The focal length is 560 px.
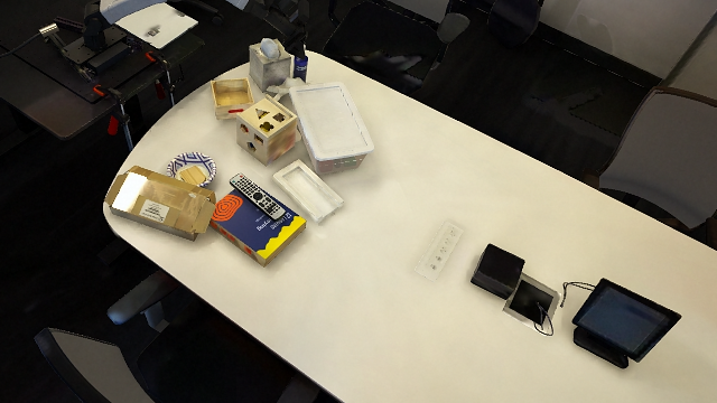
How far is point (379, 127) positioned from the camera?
2.042 m

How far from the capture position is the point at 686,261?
1.887 meters

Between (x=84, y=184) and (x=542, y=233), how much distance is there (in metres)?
2.026

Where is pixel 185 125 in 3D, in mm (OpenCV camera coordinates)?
(-590, -258, 1899)

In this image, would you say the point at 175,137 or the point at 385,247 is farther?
the point at 175,137

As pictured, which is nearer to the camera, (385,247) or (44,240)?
(385,247)

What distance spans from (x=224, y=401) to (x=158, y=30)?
1.253 metres

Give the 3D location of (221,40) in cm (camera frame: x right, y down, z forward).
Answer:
(-82.1, -96.2, 333.5)

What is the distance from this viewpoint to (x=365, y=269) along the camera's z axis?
1.672 meters

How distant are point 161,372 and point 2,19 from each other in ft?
4.233

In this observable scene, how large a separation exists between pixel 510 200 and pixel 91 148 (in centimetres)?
200.2

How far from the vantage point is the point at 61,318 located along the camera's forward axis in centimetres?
219.3

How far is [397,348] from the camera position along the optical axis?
1.536 meters

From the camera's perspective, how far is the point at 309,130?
5.929 feet

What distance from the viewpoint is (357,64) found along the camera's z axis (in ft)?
8.360

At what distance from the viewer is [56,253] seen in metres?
2.354
